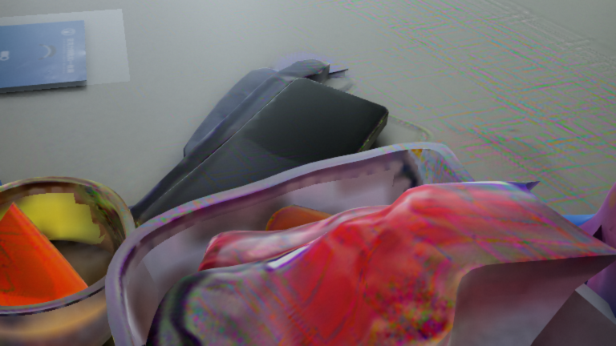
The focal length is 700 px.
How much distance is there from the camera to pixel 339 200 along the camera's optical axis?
13.05 inches

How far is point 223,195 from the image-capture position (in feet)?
0.99

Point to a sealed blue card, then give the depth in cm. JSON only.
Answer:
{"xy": [91, 47], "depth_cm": 49.7}

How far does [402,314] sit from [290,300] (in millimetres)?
40

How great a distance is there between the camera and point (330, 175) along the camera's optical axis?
0.32 m

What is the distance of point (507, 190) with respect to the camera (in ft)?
0.81

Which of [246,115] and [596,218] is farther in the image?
[246,115]

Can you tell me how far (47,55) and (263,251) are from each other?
0.29 meters

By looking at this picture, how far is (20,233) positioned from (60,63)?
20.0 cm

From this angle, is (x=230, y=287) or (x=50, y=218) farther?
(x=50, y=218)

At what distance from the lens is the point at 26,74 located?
0.47 metres

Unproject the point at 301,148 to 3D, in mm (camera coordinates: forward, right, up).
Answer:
(407, -4, 14)

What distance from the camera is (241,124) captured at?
0.42 metres

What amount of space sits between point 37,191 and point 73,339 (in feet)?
0.26

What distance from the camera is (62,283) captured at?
0.30 meters

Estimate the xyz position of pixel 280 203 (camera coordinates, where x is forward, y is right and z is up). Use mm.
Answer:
(317, -12, -14)

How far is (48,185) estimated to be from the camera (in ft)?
1.09

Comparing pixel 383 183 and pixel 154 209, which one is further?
pixel 154 209
